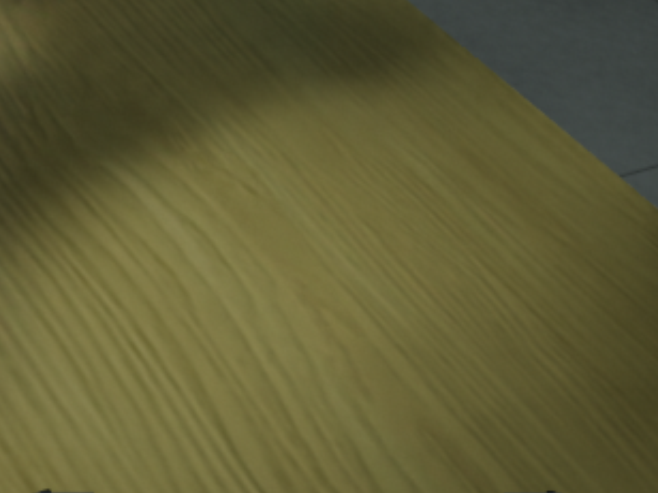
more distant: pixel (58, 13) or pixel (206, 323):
Pixel (58, 13).
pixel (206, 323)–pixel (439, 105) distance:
19 centimetres.
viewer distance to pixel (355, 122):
60 centimetres.
